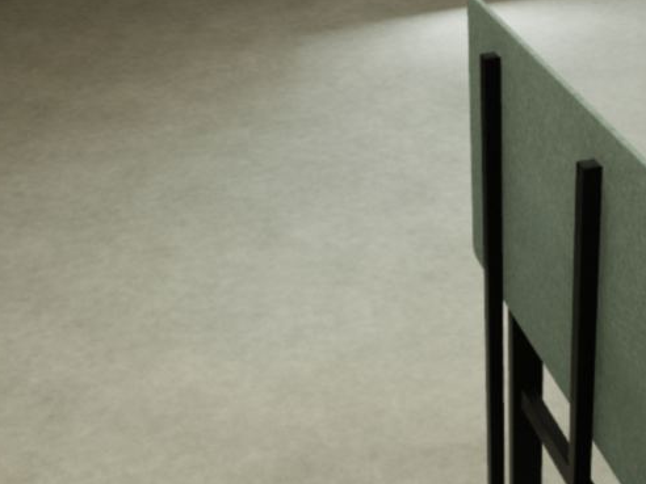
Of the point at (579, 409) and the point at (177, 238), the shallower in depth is the point at (579, 409).
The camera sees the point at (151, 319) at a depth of 2.72 m.
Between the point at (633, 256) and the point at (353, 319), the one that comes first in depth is the point at (633, 256).
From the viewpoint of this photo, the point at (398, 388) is 2.43 m away.
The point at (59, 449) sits 2.36 m from the camera.
